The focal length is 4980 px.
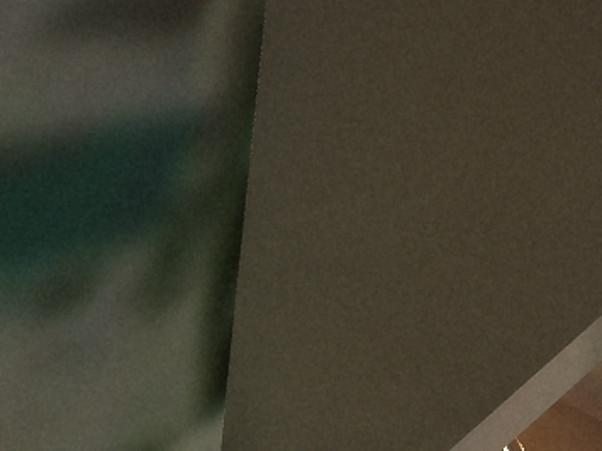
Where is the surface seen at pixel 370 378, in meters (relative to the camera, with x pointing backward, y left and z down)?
(-1.084, -0.015, 0.033)

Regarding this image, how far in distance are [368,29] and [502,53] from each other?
0.032 meters

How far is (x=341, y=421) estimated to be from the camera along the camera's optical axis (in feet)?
3.527

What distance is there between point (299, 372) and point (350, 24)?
0.361 ft

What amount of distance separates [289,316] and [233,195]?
10.9cm

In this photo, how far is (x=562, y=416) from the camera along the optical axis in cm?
144.3

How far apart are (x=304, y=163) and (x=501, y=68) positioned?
57 millimetres

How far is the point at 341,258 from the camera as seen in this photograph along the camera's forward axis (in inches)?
43.64

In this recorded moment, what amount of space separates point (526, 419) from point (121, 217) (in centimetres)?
17.3

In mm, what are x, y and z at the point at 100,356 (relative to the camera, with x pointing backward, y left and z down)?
(-980, 39, 26)

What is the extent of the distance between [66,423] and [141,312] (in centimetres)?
2.6

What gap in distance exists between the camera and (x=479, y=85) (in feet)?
3.771

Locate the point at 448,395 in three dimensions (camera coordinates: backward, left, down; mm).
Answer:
(-1083, -32, 37)

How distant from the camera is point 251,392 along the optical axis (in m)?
1.079

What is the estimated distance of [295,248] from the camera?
3.640ft

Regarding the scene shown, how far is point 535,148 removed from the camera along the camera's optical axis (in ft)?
3.730

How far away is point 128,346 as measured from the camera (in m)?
0.988

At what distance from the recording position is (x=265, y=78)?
1145 mm
